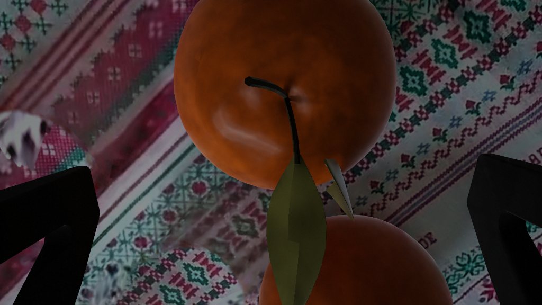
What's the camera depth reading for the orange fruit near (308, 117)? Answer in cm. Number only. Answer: 13
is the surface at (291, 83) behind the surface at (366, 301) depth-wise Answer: no
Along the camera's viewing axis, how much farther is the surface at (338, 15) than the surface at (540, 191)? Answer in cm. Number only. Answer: 5
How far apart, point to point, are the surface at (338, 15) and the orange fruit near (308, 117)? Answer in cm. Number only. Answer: 3
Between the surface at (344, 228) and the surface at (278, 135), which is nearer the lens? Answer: surface at (278, 135)
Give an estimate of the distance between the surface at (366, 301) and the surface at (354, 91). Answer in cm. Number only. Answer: 7
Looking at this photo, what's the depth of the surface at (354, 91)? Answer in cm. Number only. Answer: 13
